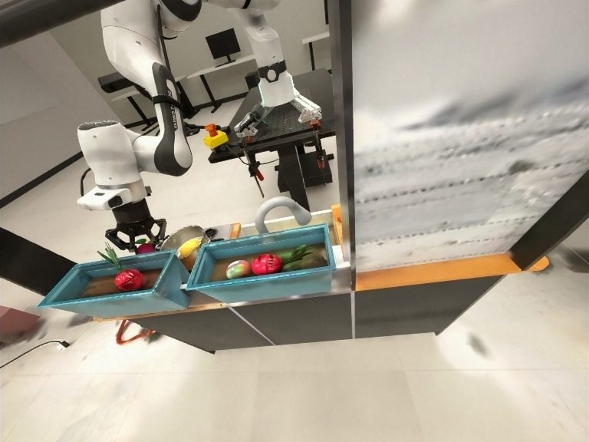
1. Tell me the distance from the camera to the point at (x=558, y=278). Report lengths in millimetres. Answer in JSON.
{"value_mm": 850}
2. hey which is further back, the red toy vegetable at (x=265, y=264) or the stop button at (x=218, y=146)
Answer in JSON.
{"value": "stop button"}
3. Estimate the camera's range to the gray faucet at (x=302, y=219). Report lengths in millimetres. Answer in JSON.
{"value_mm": 426}
